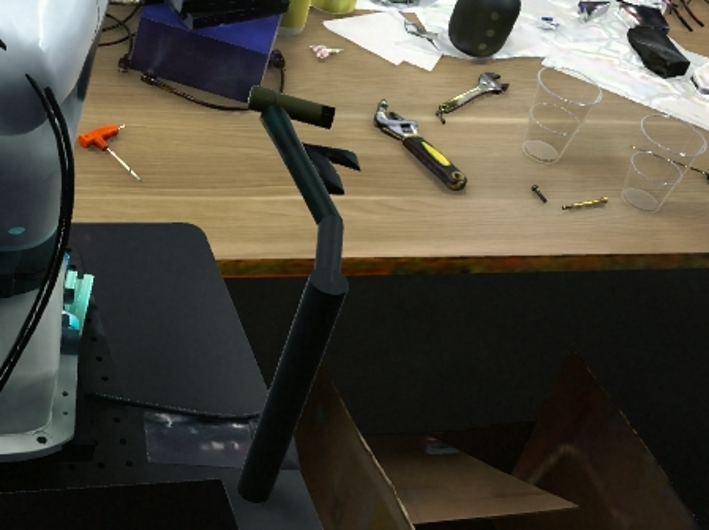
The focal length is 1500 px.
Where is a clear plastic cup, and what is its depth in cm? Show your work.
Location: (558, 128)
Endpoints: (523, 151), (579, 72)
Span in pixels = √((579 - 523)² + (151 - 72)²) = 97 px
Physical span ≈ 12.8 cm
Depth = focal length × physical span / span in pixels = 1500 × 12.8 / 97 = 197.9 cm
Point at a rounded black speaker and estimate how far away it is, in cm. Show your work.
Location: (495, 3)
Endpoints: (450, 19), (519, 14)
Span in pixels = √((519 - 450)² + (19 - 14)²) = 69 px
Physical span ≈ 10.1 cm
Depth = focal length × physical span / span in pixels = 1500 × 10.1 / 69 = 219.6 cm
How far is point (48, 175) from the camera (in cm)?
116.7
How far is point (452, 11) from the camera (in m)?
2.30
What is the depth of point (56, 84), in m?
1.03
